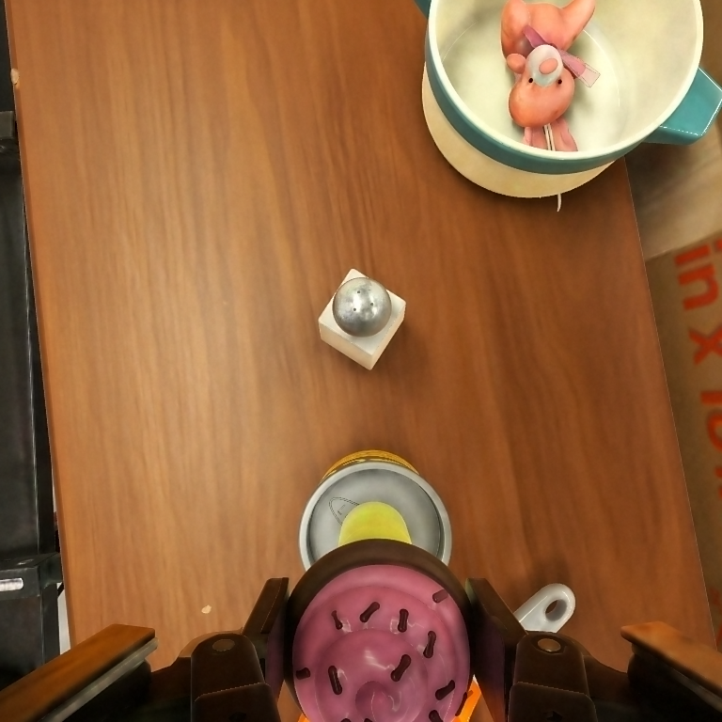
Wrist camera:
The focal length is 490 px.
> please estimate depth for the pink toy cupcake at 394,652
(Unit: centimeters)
approx. 10.7cm
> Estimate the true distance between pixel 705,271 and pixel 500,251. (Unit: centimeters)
approx. 11.2cm
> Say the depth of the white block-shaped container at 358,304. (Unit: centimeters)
approx. 19.7cm
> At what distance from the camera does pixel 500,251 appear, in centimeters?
approx. 28.0cm
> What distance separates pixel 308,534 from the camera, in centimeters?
approx. 22.1cm
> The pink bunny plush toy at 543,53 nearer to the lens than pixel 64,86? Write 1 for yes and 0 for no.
1
